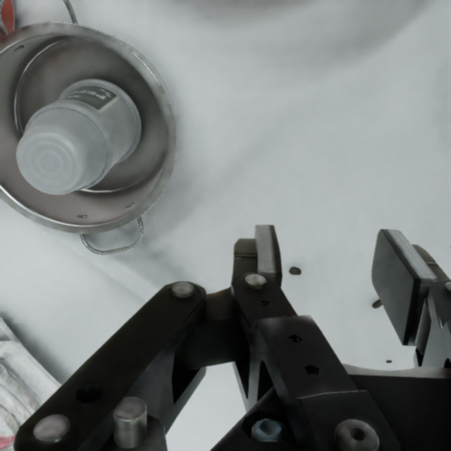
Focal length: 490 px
How long is a straight line from the fingertips to pixel (383, 325)?
=> 16.1 cm.
gripper cam: up or down to line up with the grey container at (63, 129)?
=> Up.
With depth held fixed, what translation aligns the gripper with pixel (433, 33)?
=> 6.5 cm right, 6.8 cm up.
